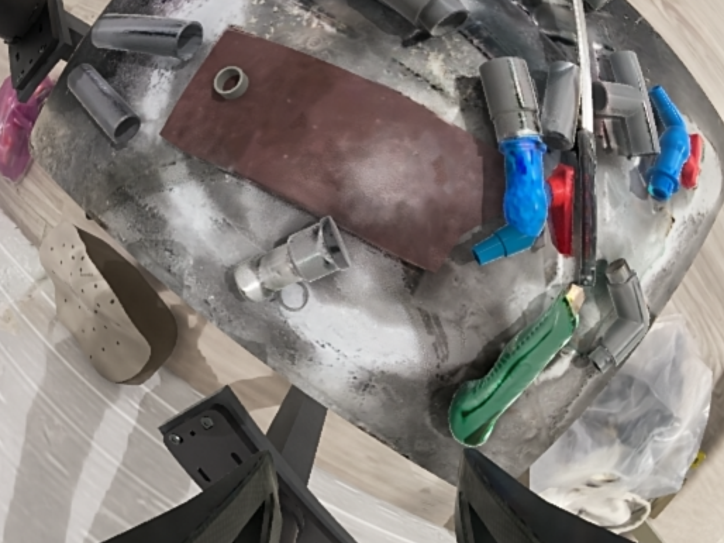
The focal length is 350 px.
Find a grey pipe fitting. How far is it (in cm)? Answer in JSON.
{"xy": [254, 282], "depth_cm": 20.1}
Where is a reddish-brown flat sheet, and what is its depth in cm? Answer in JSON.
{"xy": [386, 172], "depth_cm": 21.0}
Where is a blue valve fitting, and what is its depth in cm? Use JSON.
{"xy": [548, 195], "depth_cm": 19.7}
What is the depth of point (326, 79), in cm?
19.4
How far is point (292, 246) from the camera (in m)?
0.197
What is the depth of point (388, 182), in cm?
21.1
